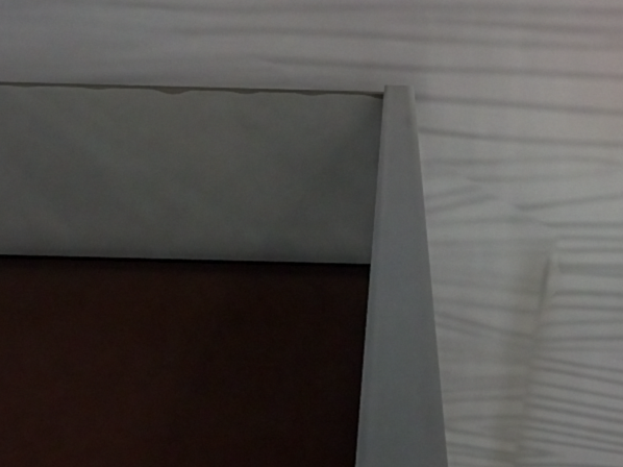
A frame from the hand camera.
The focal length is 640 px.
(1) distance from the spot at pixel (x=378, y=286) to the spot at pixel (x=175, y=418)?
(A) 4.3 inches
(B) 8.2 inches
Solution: (A) 4.3 inches
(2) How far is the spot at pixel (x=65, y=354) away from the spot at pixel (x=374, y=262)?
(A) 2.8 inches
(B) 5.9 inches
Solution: (B) 5.9 inches
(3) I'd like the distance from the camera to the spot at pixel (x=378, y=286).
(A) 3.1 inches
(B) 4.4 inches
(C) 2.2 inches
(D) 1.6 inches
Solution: (B) 4.4 inches
